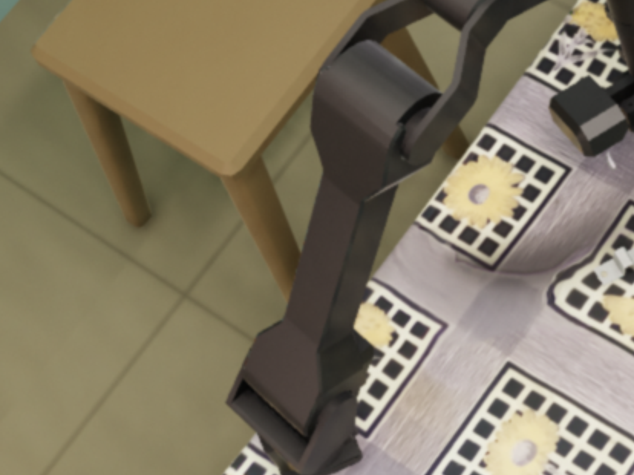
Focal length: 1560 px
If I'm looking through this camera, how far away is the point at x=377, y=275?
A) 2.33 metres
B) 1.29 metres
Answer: B)
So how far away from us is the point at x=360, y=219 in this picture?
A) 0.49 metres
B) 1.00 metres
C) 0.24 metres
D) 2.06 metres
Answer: B)
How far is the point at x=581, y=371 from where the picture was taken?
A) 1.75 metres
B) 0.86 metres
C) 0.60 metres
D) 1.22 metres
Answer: D)
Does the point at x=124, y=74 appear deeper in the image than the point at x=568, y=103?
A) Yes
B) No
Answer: A)
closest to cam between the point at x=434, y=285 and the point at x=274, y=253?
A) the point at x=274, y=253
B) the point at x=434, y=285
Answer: B)
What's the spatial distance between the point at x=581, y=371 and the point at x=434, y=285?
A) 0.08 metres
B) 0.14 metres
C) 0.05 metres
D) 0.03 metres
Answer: B)
